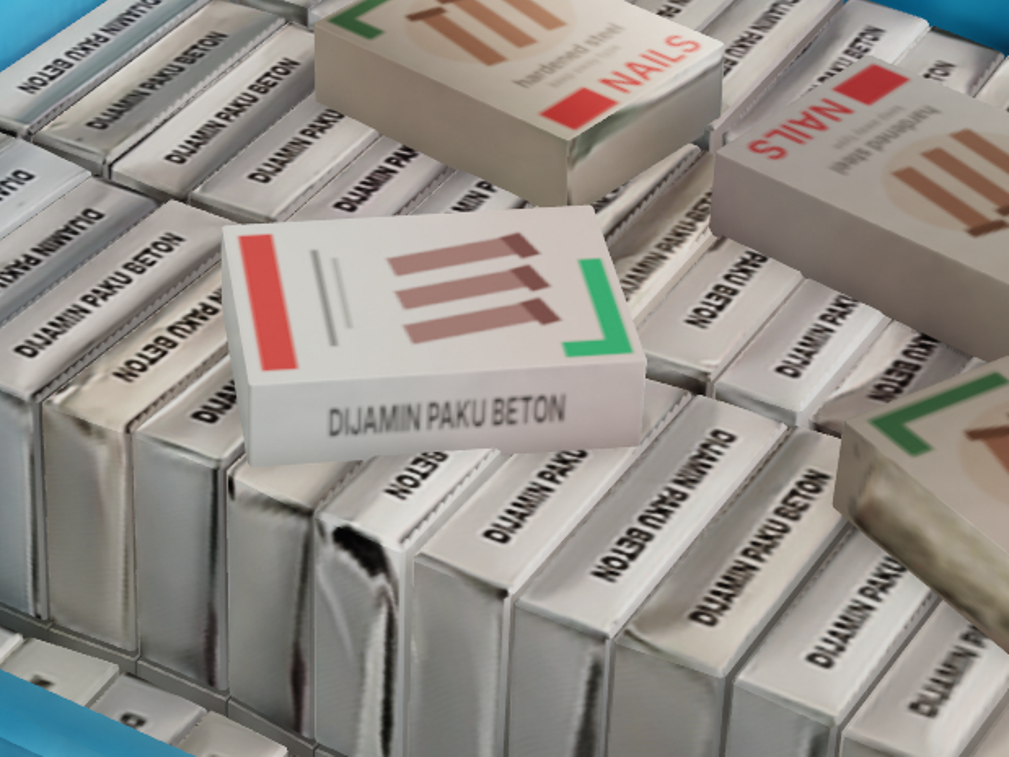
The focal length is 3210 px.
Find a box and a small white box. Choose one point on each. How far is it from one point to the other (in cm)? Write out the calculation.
Box: pixel (530, 54), depth ≈ 84.7 cm
Small white box: pixel (568, 349), depth ≈ 73.5 cm
Offset across the image ≈ 7.6 cm
Depth offset = 84.7 - 73.5 = 11.2 cm
Straight-line distance = sqrt(offset across the image^2 + depth offset^2) = sqrt(7.6^2 + 11.2^2) = 13.5 cm
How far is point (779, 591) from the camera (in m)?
0.701
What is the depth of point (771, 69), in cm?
89.0
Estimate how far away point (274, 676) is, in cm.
75.5
